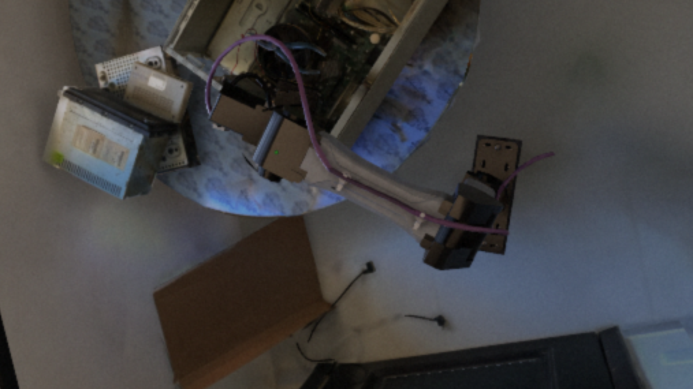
[request] How far does the small beige vented box at 145,94 lie from the point of view of this shot? Reply in plain English.
[reply] The camera is 1.32 metres from the small beige vented box at 145,94.
[request] Say which is nearer to the lens: pixel 356,36 or the brown rectangular panel at 272,273. Reply in plain English.
[reply] Going with pixel 356,36.
[request] Looking at this photo, what's the depth of pixel 175,94? Reply in plain English.
[reply] Around 1.30 metres.
[request] Going by depth from the camera, is pixel 218,337 the nearer one relative to pixel 129,150?
[reply] No
[request] Out of pixel 442,366 and pixel 279,153, which is closer in? Reply in plain English.
[reply] That's pixel 279,153.
[request] Estimate depth: pixel 500,247. Reply in plain English.
[reply] Roughly 1.22 metres.
